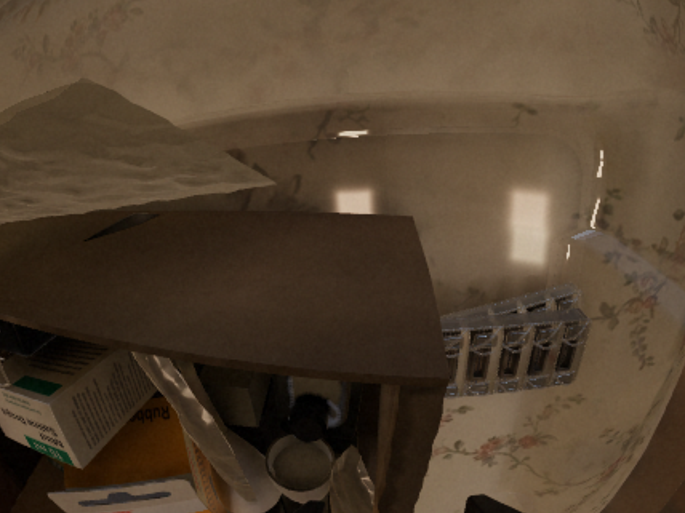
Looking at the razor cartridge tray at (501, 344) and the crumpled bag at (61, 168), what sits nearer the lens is the crumpled bag.
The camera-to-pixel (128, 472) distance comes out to 10 cm.
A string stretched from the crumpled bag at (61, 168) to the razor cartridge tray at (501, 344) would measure 17 cm.
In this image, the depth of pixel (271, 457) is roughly 16 cm.
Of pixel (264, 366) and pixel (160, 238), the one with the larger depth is pixel (160, 238).
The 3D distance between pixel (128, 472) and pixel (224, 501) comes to 7 cm.
